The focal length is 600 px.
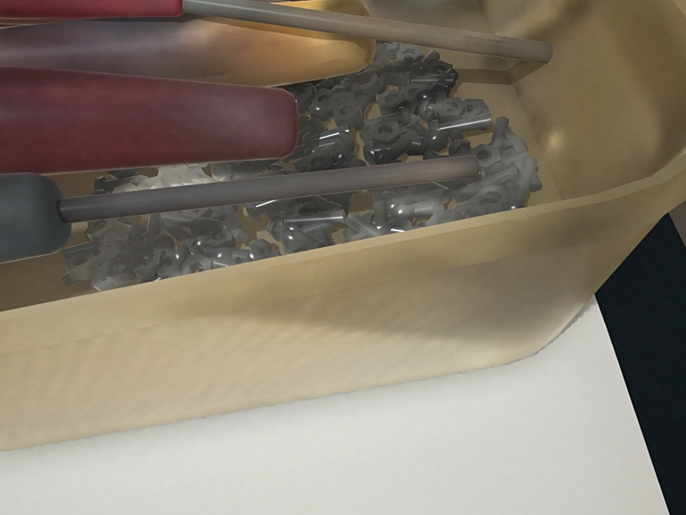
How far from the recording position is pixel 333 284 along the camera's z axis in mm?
91

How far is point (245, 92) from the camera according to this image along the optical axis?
137 mm

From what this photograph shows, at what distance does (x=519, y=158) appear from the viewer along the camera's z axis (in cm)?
13.9

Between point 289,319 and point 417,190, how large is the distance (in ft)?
0.179

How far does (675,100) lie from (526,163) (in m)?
0.037

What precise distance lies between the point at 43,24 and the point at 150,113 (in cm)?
4.5

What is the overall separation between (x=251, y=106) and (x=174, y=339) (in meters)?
0.060

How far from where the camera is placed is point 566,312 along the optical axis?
0.116 metres

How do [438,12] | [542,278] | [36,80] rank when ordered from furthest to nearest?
[438,12] > [36,80] > [542,278]

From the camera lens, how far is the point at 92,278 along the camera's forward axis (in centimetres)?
14.1

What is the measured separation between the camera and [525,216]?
0.275ft

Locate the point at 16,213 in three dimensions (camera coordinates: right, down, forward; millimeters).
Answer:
(-59, -8, 105)

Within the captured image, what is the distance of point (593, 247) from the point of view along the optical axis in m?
0.093

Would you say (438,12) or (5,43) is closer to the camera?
(5,43)

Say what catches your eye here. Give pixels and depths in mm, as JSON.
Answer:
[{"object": "dark red screwdriver", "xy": [97, 120], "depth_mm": 127}]

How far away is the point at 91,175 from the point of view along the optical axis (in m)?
0.170

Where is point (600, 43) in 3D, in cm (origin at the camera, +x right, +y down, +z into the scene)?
(5.2, -4.3, 12.3)

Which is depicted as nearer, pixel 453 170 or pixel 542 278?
pixel 542 278
